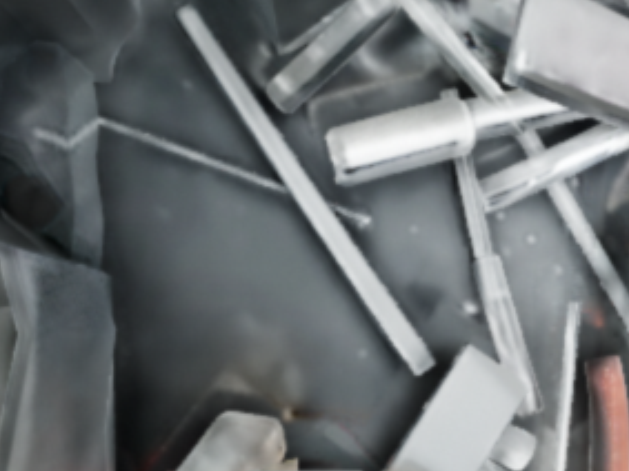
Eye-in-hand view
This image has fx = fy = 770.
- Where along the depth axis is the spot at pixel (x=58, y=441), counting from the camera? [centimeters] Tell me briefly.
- The spot at pixel (x=58, y=441) sits 19.5 cm from the camera.
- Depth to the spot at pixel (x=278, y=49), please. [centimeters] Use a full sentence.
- The spot at pixel (x=278, y=49) lies at roughly 27.2 cm from the camera.
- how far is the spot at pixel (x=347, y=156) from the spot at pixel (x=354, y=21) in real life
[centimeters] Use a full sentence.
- As the crow flies, the spot at pixel (x=354, y=21) to the spot at pixel (x=347, y=156) is 4.2 cm.
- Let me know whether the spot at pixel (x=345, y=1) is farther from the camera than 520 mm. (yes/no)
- no
